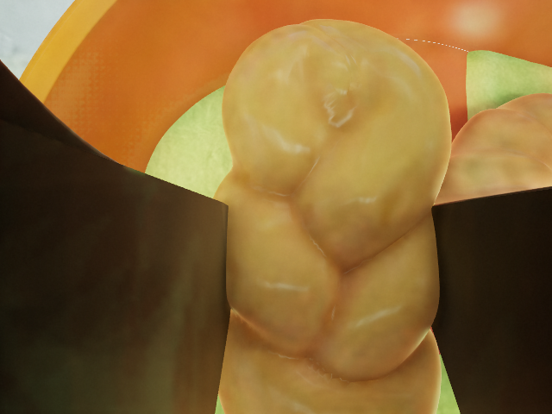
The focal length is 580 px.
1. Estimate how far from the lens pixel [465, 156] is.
122 millimetres or so.
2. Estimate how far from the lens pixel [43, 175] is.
25 millimetres or so.
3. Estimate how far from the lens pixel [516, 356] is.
64 millimetres or so.
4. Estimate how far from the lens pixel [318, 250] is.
86 millimetres or so.
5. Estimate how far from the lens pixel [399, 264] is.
87 millimetres or so.
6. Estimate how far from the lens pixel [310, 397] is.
87 millimetres or so.
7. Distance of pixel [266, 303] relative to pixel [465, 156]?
Somewhere around 60 millimetres.
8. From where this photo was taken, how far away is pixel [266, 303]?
About 85 millimetres from the camera.
